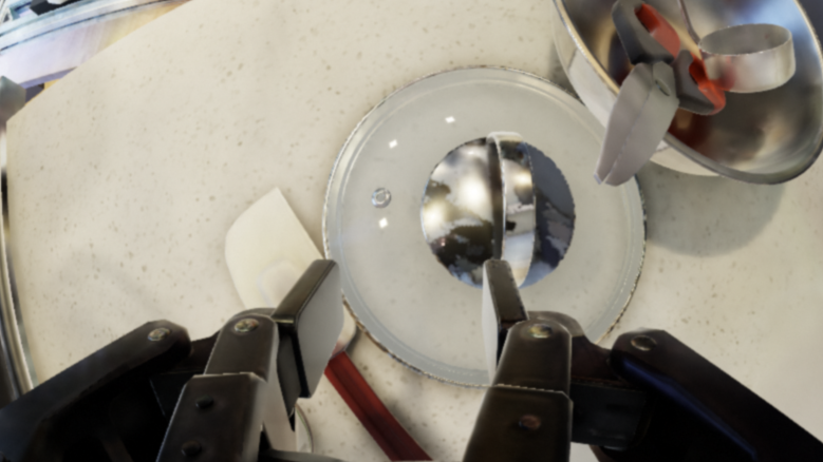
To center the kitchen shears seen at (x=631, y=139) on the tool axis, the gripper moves 2.9 in right and 1.7 in up.
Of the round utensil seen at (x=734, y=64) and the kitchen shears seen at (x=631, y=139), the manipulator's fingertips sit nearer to the kitchen shears.
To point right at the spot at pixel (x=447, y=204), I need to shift 0.4 in right and 0.3 in up.
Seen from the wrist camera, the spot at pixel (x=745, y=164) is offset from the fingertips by 7.3 in right.
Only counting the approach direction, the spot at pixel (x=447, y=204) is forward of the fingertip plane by 3.0 in.
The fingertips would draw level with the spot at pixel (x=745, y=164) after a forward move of 3.8 in.
